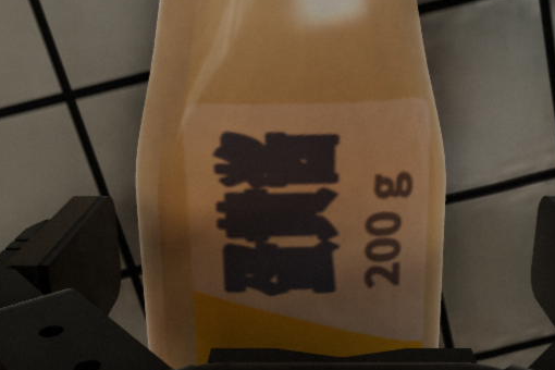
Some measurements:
Question: Horizontal alignment with the spot at (458, 188) requires moving which way, left or right? Reply in plain English.
Answer: Measured against the claw, the spot at (458, 188) lies right.

Question: Horizontal alignment with the spot at (538, 149) requires moving which way, left or right? Reply in plain English.
Answer: Measured against the claw, the spot at (538, 149) lies right.

Question: In the direction the gripper is pointing, how far off is the spot at (458, 188), in mm? Reply in plain English.
Answer: To be level with the spot at (458, 188), the gripper must still advance 29 mm.

Question: Depth of the spot at (538, 149) from the viewer, in mm? Reply in plain English.
Answer: The estimated depth of the spot at (538, 149) from the camera is 174 mm.

